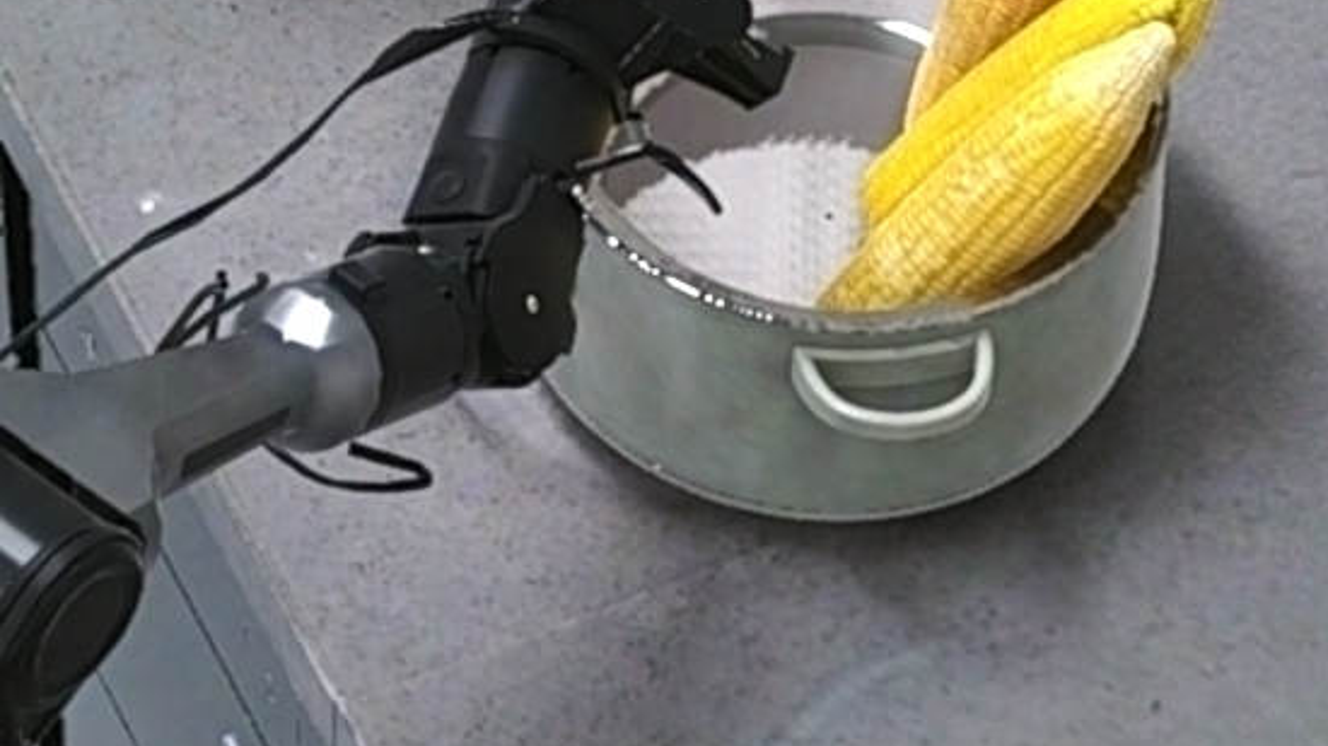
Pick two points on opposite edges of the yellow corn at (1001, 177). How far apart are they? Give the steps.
Real span: about 4.9 cm
Endpoints: (966, 140), (1059, 238)
Span in the image = sqrt((1059 - 966)^2 + (238 - 140)^2) = 135 px
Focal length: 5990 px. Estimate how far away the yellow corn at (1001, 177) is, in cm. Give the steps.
Depth = focal length * real span / span in the image = 5990 * 4.9 / 135 = 217.4 cm
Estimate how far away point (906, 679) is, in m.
2.230
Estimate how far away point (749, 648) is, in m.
2.234
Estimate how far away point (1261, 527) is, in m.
2.281
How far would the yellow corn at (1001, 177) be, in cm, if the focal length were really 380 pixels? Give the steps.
Depth = focal length * real span / span in the image = 380 * 4.9 / 135 = 13.8 cm
